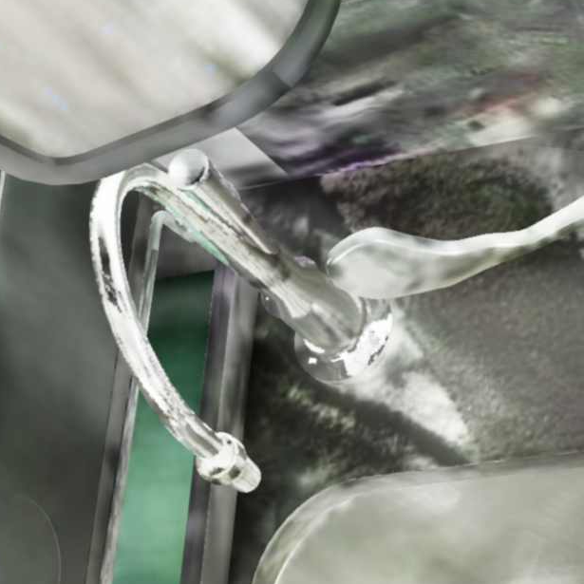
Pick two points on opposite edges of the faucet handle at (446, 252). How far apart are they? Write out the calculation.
Actual span ≈ 7.5 cm
Edge pixels: (326, 271), (566, 235)
Apparent span = √((566 − 326)² + (271 − 235)²) = 243 px
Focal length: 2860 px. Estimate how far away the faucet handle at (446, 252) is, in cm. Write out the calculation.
Distance = focal length × actual span / apparent span = 2860 × 7.5 / 243 = 88.3 cm
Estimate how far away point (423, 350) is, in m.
0.960
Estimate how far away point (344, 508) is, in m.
0.970
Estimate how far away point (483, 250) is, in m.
0.876
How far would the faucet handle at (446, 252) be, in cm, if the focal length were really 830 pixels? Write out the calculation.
Distance = focal length × actual span / apparent span = 830 × 7.5 / 243 = 25.6 cm
